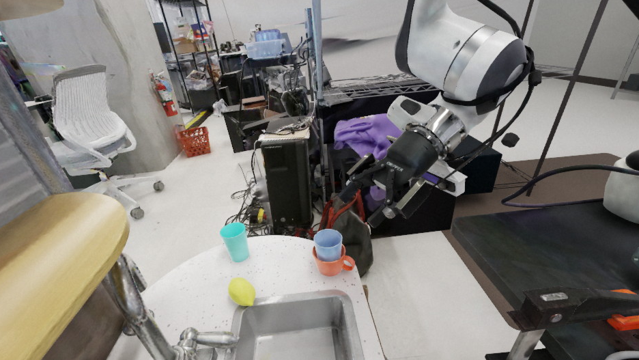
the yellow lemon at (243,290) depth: 41.1 cm
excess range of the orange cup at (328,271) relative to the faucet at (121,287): 21.8 cm
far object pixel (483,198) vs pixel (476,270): pixel (483,198)
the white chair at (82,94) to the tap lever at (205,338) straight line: 177.3 cm
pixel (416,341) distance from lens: 91.4 cm
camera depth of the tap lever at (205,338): 33.9 cm
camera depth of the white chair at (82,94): 145.5 cm
